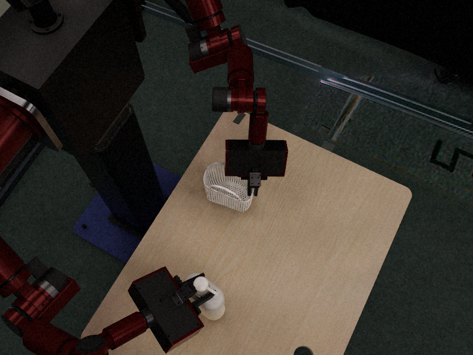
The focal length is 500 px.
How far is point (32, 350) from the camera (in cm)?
100.3
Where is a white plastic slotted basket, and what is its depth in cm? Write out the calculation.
Pixel: (225, 201)
Edge pixels: (203, 176), (252, 194)
Size in pixels = sqrt((252 - 203)^2 + (194 - 176)^2) = 52 px
Real size ≈ 14.9 cm
Distance from the camera = focal length * real size / size in pixels = 500 * 14.9 / 52 = 143.3 cm
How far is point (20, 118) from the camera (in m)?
1.006
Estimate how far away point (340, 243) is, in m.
1.356
